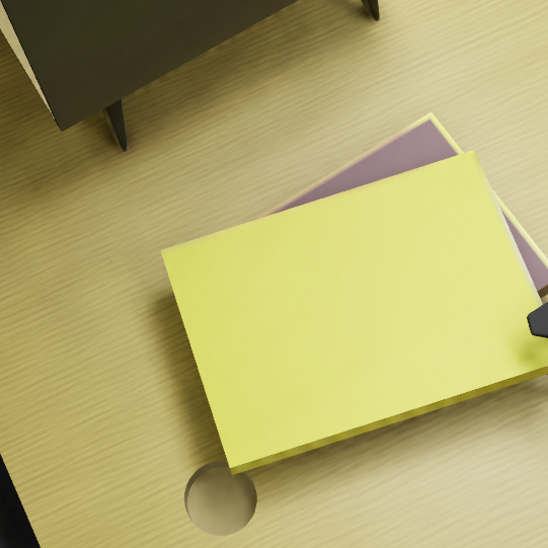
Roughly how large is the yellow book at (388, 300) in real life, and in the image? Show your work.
Real size ≈ 24.7 cm
Endpoints: (196, 362), (522, 257)
Size in pixels = sqrt((522 - 196)^2 + (362 - 257)^2) = 342 px
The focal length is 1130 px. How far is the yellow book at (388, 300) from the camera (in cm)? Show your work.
Depth = focal length * real size / size in pixels = 1130 * 24.7 / 342 = 81.6 cm
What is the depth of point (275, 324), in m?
0.82
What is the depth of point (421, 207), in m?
0.83
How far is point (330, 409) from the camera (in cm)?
79.2
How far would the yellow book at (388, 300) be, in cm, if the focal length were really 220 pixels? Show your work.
Depth = focal length * real size / size in pixels = 220 * 24.7 / 342 = 15.9 cm
